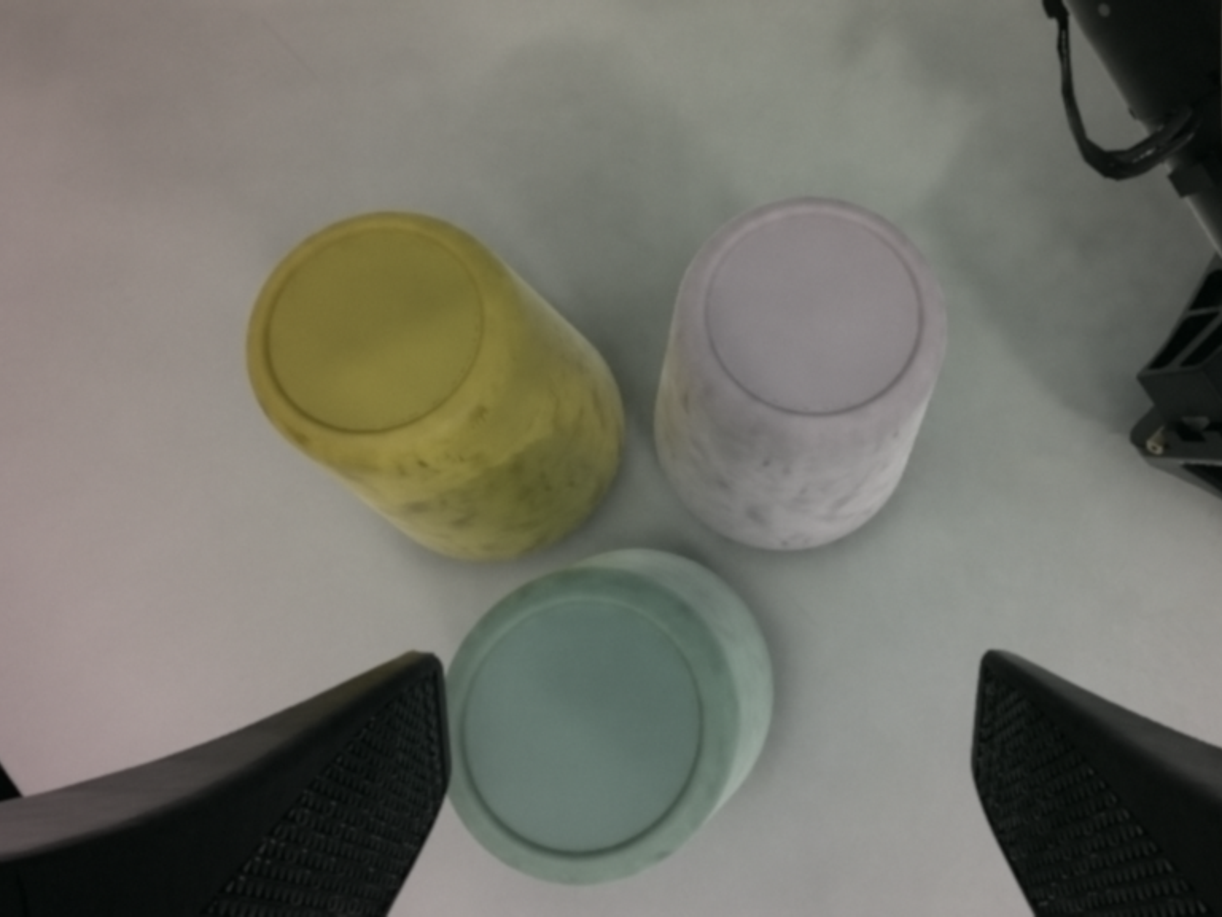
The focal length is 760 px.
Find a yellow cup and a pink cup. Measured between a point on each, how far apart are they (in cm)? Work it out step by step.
Yellow cup: at (350, 330), depth ≈ 15.5 cm
Pink cup: at (837, 343), depth ≈ 15.2 cm
Difference across the image ≈ 9.9 cm
Depth difference = 15.5 - 15.2 = 0.3 cm
Total distance = √(difference across the image² + depth difference²) = √(9.9² + 0.3²) = 9.9 cm
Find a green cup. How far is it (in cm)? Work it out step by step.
Location: (646, 658)
Opposite edges: (494, 605), (709, 819)
Apparent size = √((709 - 494)² + (819 - 605)²) = 303 px
Actual size ≈ 5.5 cm
Distance from the camera = focal length · actual size / apparent size = 760 · 5.5 / 303 = 13.8 cm
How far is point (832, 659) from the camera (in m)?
0.221
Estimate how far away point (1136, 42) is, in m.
0.181
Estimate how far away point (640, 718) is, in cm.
13.8
